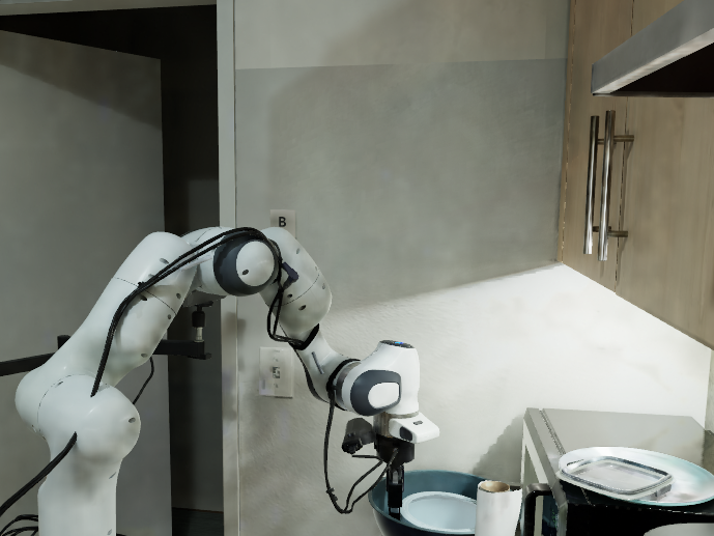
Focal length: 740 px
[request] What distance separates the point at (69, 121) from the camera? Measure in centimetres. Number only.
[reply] 230
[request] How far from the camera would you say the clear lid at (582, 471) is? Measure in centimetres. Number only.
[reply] 119
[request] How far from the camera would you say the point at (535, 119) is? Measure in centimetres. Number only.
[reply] 155
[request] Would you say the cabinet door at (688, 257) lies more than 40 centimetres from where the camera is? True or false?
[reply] true
